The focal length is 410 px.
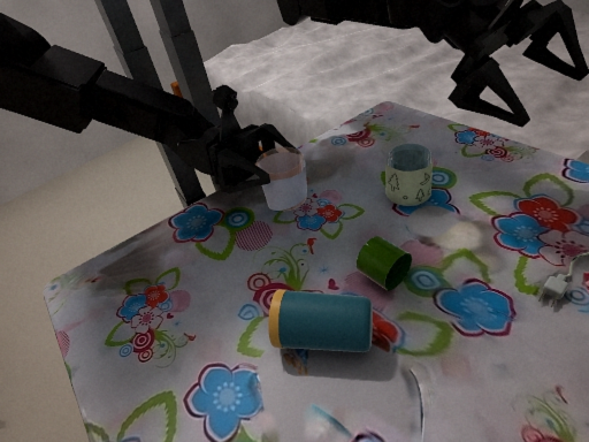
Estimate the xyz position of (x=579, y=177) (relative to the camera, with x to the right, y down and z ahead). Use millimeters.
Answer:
(417, -63, 595)

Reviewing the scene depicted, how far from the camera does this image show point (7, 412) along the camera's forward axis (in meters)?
1.281

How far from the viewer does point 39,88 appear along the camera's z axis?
591 millimetres

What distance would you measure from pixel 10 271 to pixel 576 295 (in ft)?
6.732

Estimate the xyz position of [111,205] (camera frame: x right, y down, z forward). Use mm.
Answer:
(-917, -78, 2033)

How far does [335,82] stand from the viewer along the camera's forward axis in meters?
1.513

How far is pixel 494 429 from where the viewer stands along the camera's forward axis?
37.1 centimetres

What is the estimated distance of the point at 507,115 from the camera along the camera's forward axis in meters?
0.449

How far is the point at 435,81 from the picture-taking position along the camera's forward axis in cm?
140.5

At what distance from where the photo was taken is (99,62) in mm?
650

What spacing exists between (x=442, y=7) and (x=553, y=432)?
0.444 m

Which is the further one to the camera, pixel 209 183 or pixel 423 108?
pixel 209 183

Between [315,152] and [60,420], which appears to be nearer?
[315,152]

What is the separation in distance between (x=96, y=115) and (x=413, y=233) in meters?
0.534

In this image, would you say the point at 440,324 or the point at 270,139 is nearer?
the point at 440,324

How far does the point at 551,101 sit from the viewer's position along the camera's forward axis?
1.200 metres

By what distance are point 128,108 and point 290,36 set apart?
60.72 inches
